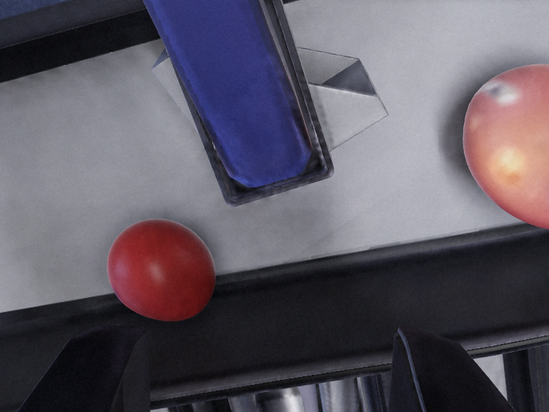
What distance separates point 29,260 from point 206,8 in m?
0.13

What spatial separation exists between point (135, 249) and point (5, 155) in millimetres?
53

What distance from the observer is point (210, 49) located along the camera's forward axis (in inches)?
5.59

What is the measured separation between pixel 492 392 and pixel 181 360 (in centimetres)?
10.8

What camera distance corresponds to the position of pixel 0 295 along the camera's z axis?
0.24 metres

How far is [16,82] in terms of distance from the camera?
8.49 inches

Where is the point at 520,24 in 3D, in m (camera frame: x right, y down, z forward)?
(0.068, -0.050, 0.210)

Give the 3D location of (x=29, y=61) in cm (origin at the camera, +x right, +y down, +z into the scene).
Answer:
(-7.0, -4.1, 21.4)

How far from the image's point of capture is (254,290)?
0.791 ft

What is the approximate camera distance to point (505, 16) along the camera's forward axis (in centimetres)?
20.9

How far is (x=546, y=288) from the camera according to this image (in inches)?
8.32

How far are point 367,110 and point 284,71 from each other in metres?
0.03

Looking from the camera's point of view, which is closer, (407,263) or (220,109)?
(220,109)

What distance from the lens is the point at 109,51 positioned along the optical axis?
213 millimetres

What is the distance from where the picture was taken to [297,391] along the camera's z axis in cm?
25.3

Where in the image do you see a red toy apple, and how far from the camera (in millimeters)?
(164, 262), 207 millimeters

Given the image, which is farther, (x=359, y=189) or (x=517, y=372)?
(x=517, y=372)

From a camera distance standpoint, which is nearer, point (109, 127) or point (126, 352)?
point (126, 352)
